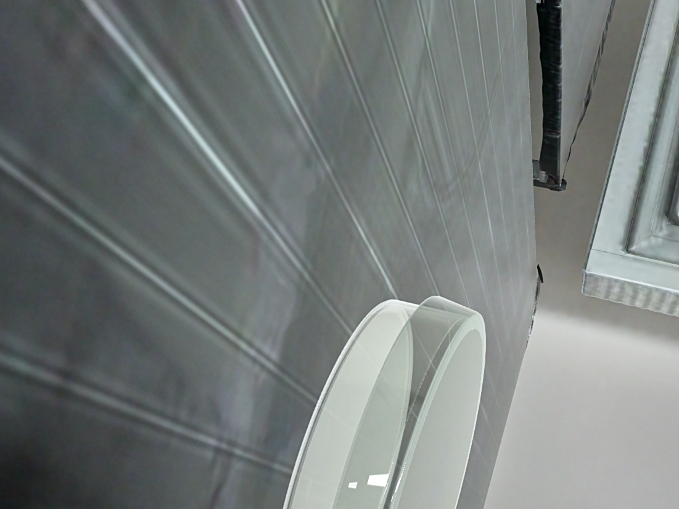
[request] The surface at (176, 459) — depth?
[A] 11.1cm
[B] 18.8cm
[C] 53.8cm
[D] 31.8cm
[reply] A
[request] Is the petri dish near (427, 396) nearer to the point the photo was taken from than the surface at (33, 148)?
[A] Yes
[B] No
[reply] B
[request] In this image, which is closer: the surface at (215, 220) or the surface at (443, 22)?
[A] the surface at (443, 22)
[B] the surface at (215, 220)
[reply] B
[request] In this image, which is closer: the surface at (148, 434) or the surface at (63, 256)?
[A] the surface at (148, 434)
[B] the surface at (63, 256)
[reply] B
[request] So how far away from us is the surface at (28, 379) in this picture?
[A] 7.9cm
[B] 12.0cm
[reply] A
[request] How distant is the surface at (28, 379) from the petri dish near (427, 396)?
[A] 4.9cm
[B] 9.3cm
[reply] B
